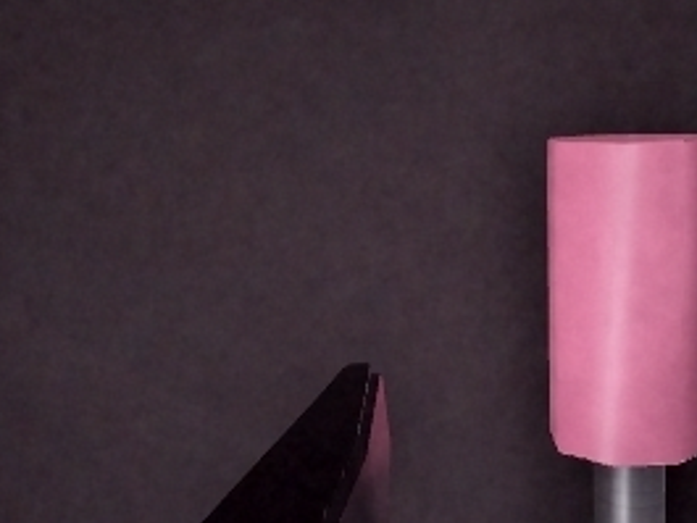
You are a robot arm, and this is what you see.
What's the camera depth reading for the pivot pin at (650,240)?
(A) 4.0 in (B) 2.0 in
A
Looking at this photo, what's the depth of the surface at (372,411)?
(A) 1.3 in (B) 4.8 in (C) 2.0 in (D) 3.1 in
D
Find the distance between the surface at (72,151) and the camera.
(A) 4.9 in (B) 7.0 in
A
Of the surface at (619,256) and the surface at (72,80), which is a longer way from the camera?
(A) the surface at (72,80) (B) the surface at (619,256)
A
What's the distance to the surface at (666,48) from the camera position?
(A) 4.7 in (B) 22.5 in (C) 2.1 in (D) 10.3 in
A
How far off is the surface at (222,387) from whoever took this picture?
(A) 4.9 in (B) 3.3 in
A
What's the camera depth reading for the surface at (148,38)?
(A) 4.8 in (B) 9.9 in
A
